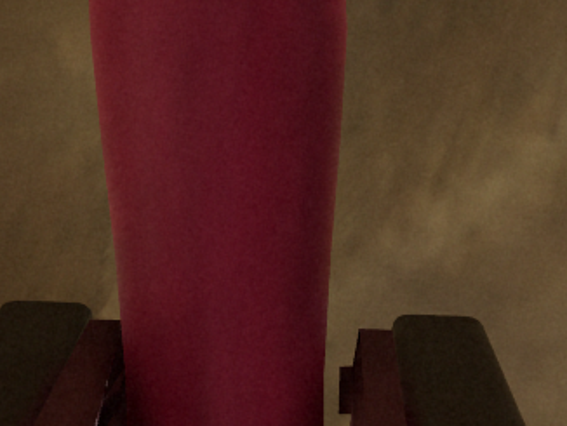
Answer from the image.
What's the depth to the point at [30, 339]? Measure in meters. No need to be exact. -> 0.07 meters
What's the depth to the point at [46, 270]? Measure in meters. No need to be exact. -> 0.20 meters
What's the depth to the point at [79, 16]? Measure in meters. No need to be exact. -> 0.25 meters
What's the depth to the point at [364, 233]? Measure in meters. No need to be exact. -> 0.14 meters
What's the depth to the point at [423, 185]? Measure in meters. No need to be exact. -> 0.14 meters
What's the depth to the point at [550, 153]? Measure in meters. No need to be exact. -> 0.13 meters
